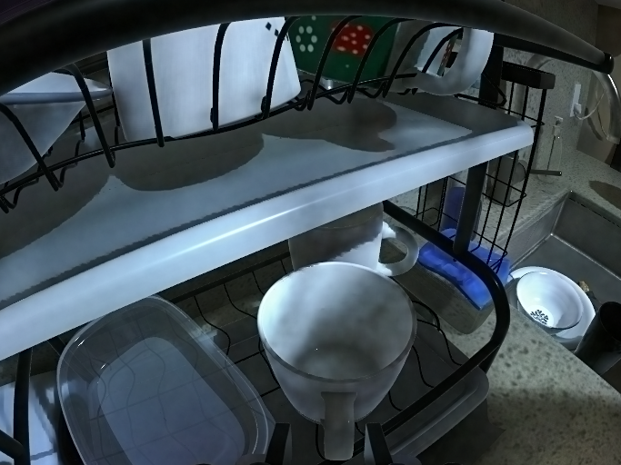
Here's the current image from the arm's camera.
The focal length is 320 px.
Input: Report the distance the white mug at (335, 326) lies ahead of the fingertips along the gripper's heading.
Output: 14.3 centimetres.
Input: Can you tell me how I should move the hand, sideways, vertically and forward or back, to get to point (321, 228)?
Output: Left 0.6 centimetres, up 11.6 centimetres, forward 13.1 centimetres.
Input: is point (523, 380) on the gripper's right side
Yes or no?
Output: Yes.
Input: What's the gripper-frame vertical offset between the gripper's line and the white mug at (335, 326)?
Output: Up 2.8 centimetres.
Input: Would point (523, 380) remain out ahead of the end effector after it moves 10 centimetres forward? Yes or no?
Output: Yes.
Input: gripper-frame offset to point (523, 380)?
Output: Right 23.1 centimetres, down 5.9 centimetres, forward 17.0 centimetres.
